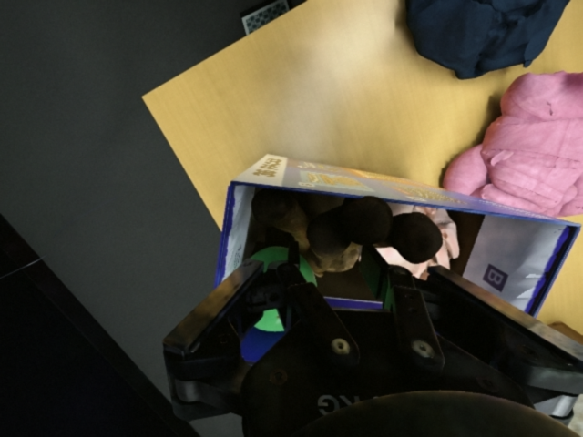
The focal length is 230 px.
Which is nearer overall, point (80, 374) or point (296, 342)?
point (296, 342)

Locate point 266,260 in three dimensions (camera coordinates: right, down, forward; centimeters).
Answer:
(-2.2, 3.8, 20.3)

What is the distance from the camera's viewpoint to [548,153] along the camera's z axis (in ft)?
0.90

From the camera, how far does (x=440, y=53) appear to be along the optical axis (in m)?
0.28

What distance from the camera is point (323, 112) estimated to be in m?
0.34

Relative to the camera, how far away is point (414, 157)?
35.9cm

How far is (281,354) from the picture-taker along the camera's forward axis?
0.07 meters

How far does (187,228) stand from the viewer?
121.0 cm

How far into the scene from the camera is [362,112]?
33.9 centimetres

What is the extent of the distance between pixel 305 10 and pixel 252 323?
379 millimetres

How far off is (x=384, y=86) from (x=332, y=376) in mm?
372

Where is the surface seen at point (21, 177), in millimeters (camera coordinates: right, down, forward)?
(-1348, -207, 1135)

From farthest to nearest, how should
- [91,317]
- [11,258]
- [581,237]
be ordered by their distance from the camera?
[91,317]
[11,258]
[581,237]

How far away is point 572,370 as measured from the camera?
7.0cm

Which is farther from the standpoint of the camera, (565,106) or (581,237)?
(581,237)

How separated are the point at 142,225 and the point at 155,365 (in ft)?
3.33

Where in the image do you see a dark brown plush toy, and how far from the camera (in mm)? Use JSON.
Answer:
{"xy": [321, 248], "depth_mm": 153}

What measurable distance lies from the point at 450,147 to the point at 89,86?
4.562ft
